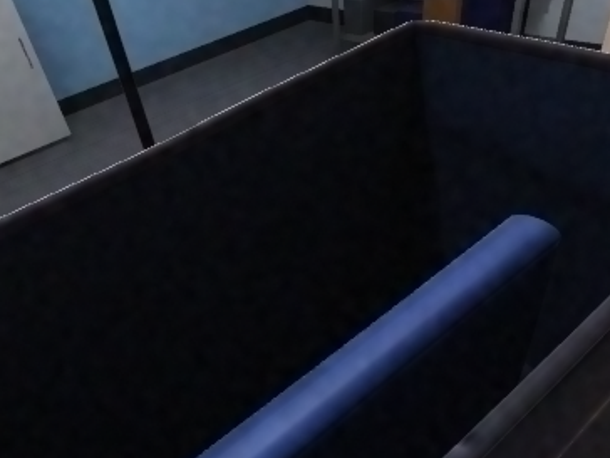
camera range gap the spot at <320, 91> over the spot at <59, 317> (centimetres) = 6.8
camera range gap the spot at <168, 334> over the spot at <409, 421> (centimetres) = 6.6
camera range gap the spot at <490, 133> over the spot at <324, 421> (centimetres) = 14.4
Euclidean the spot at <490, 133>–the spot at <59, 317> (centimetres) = 23.4
